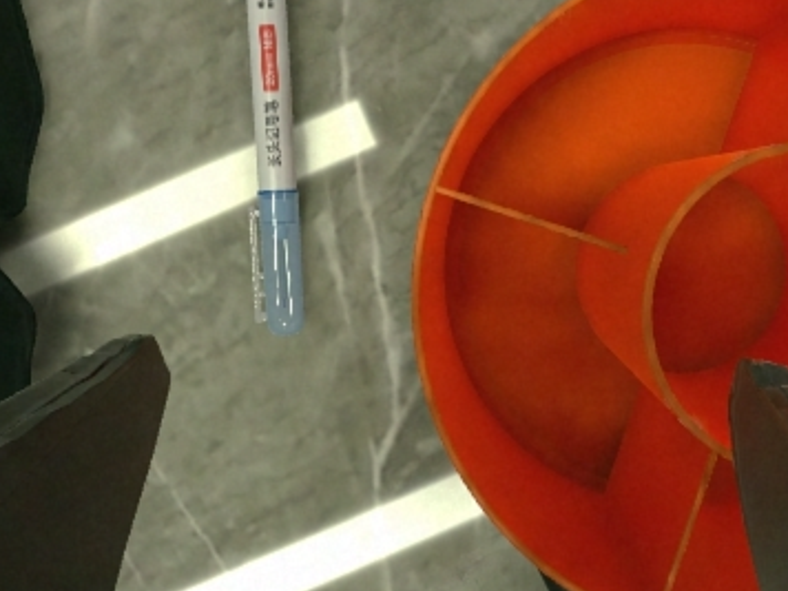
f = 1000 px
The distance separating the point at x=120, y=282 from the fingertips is 18.9 centimeters.
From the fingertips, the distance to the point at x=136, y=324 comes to 18.7 centimeters.
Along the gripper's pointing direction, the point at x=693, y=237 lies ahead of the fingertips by 10.1 centimeters.
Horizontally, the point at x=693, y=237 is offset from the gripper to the right.
